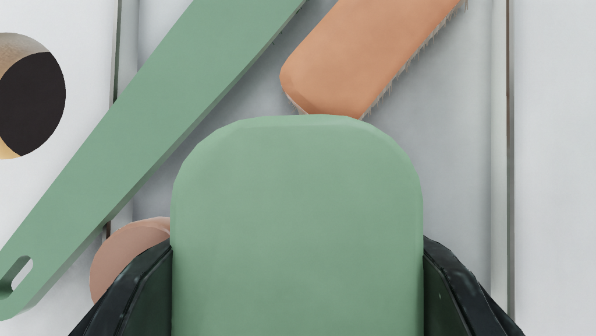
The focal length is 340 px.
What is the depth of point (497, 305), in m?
0.082
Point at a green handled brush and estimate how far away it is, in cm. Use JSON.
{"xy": [121, 167], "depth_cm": 13.1}
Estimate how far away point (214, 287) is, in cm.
9.6
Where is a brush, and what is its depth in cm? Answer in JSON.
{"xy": [365, 63], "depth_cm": 12.3}
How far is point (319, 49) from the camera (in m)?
0.123
